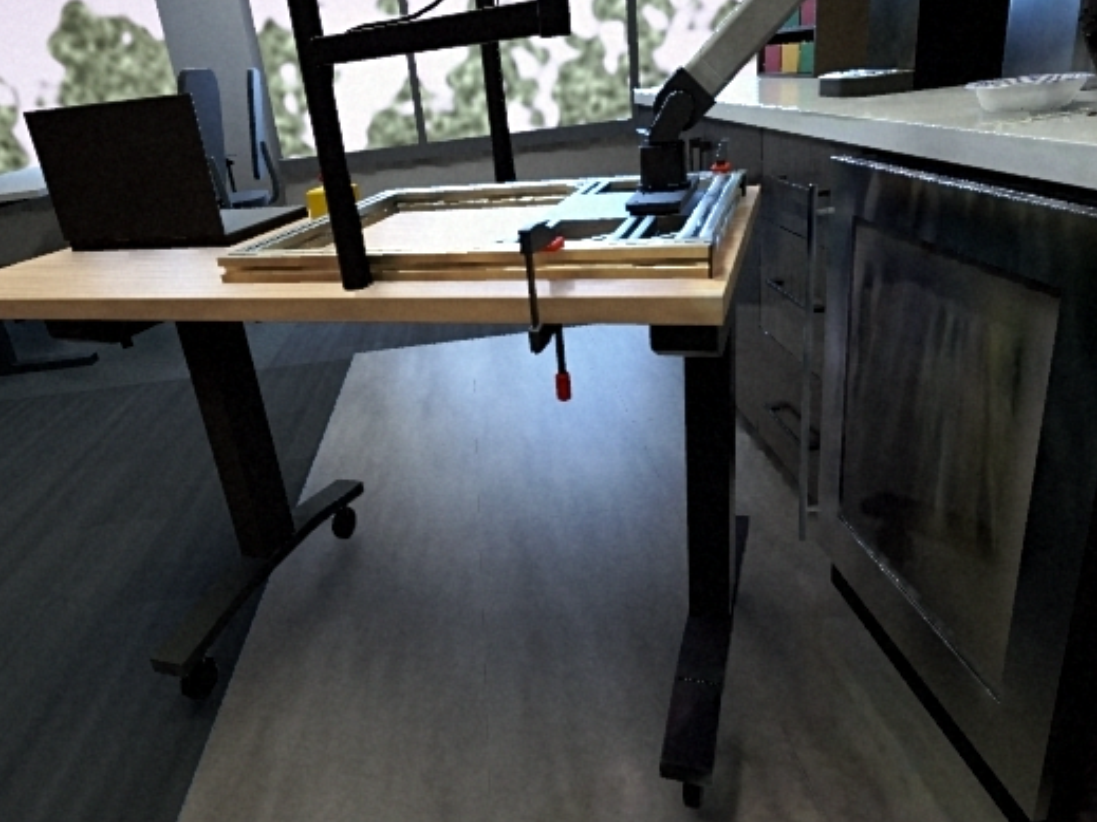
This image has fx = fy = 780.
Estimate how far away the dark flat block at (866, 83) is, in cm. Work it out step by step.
True size: about 18.5 cm
Opposite edges: (817, 83), (913, 83)
Apparent size = 913 - 817 = 96 px
Distance = focal length * true size / apparent size = 780 * 18.5 / 96 = 150.3 cm
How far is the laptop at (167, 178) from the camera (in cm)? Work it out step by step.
True size: about 24.4 cm
Opposite edges: (158, 95), (176, 249)
Apparent size = sqrt((176 - 158)^2 + (249 - 95)^2) = 155 px
Distance = focal length * true size / apparent size = 780 * 24.4 / 155 = 122.8 cm
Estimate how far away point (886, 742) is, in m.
1.168
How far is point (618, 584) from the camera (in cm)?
158.6
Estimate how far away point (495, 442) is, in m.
2.244
